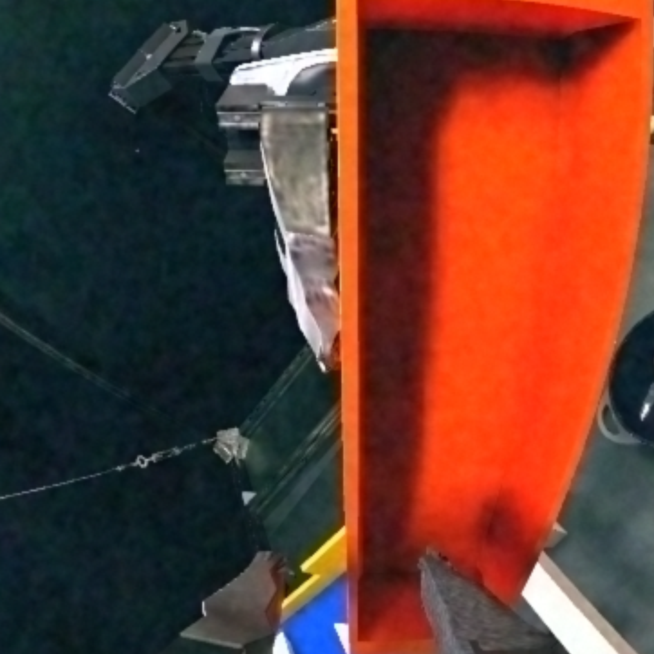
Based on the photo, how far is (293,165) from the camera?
0.121m

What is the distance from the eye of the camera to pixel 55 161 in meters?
0.563

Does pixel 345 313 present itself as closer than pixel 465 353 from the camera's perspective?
Yes

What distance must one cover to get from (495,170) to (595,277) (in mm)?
32

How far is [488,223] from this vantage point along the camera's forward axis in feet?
0.333

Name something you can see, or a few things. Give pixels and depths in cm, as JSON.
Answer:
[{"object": "trough", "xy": [472, 93], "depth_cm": 8.8}]

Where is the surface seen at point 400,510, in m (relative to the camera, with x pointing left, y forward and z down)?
(-0.023, 0.149, 0.062)

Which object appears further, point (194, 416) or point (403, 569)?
point (194, 416)

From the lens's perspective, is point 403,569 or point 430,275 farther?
point 403,569

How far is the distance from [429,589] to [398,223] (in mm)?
81

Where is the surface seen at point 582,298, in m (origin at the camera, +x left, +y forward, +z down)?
(-0.054, 0.090, -0.004)

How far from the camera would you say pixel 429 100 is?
3.51 inches

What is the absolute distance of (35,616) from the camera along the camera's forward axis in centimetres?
32.4

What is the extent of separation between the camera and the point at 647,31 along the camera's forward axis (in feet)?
0.175

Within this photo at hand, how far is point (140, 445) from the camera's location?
676 millimetres

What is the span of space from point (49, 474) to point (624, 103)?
2.016 feet

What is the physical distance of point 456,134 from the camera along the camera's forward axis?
0.092 meters

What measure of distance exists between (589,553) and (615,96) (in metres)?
0.386
